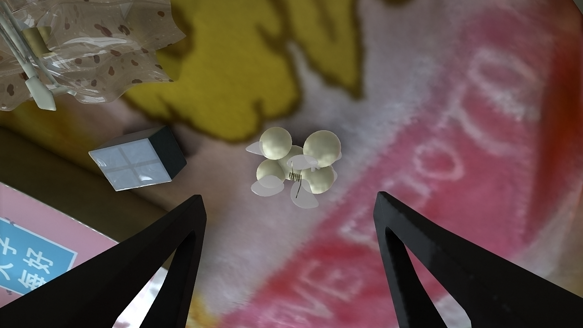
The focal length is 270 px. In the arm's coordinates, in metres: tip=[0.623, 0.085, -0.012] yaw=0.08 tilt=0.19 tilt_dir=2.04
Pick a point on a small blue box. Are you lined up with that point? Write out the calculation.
Small blue box: pixel (157, 156)
Spot straight below the gripper: (294, 163)
Gap right in the picture ≈ -0.077 m
Gap up in the picture ≈ 0.006 m
Picture right, in the arm's axes = (cos(yaw), sin(yaw)) = (cos(0.08), sin(0.08)) = (0.997, 0.080)
Picture up, in the arm's axes = (-sin(yaw), cos(yaw)) = (-0.080, 0.997)
Move = gap right * picture right + gap up * picture up = -0.077 * (0.997, 0.080) + 0.006 * (-0.080, 0.997) = (-0.077, 0.000) m
Target = tip + move = (0.623, 0.085) + (-0.077, 0.000) = (0.546, 0.085) m
Distance to move = sqrt((-0.077)^2 + 0.000^2) = 0.077 m
Lined up (within 0.02 m)? 0.077 >= 0.02, so no
